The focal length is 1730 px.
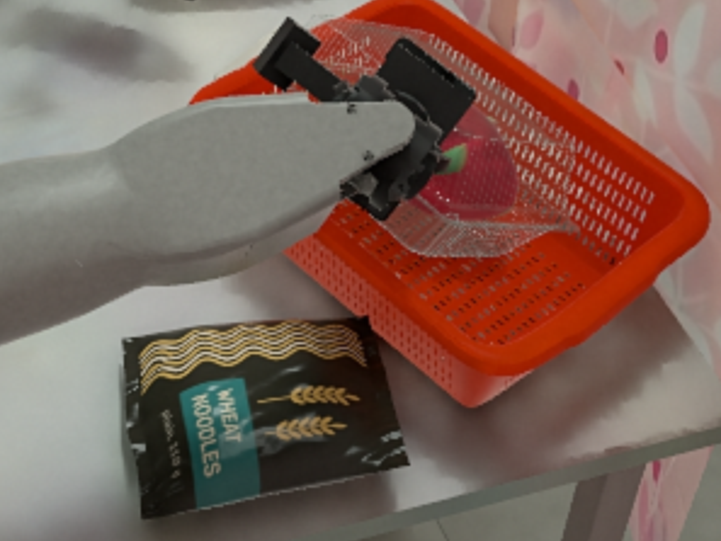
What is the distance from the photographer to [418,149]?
104.1 centimetres

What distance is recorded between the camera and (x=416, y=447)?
49.43 inches

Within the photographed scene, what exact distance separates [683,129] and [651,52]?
0.072 meters

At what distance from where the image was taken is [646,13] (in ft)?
4.529

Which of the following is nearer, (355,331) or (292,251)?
(355,331)

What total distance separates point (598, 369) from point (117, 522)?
386 millimetres

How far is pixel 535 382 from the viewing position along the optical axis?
4.298ft

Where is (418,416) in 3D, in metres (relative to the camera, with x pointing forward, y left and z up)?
(1.277, -0.042, -0.107)

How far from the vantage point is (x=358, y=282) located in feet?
4.255

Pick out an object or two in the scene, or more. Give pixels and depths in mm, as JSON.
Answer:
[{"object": "pink curtain", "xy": [683, 493], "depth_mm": 1404}]

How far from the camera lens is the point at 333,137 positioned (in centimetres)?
101.6

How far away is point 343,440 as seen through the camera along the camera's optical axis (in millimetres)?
1197

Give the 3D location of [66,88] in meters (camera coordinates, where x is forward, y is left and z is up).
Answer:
(1.511, 0.258, 0.161)

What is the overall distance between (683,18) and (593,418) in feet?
1.014

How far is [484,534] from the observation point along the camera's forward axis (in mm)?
2124

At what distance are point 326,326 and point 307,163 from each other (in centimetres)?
28.9

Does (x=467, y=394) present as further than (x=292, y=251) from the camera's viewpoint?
No
